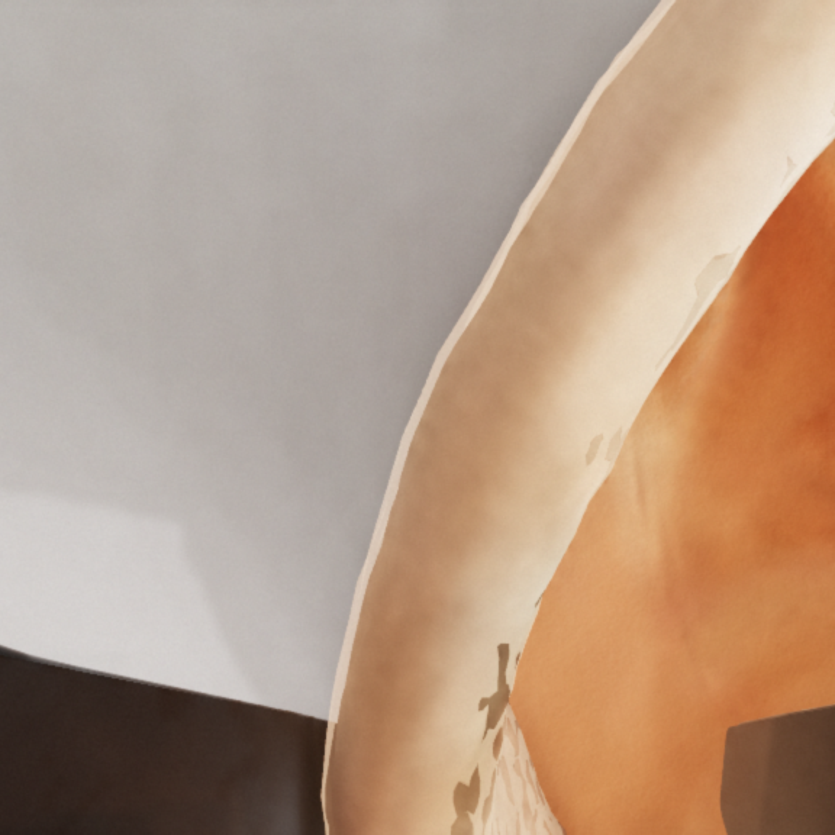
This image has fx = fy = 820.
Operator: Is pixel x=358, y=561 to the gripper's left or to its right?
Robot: Left
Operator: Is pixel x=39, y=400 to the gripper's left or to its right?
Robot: Left
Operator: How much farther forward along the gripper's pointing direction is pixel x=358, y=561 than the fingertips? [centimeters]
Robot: 5.2cm
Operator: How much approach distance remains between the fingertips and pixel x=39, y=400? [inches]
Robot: 2.1in
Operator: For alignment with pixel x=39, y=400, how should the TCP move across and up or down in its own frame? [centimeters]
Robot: 8.2cm left, 2.7cm up
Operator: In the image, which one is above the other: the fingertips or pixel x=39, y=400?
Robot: Pixel x=39, y=400
